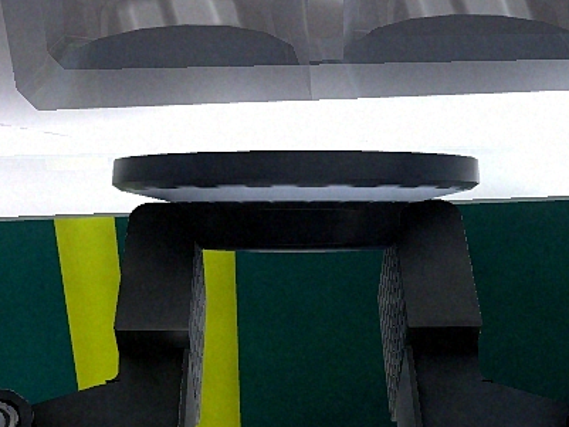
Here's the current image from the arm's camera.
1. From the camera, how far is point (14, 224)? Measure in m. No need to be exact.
0.24
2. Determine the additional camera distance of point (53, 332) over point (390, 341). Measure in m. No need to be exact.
0.15
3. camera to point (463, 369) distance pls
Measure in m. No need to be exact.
0.10
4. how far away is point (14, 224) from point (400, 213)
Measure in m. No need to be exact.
0.16
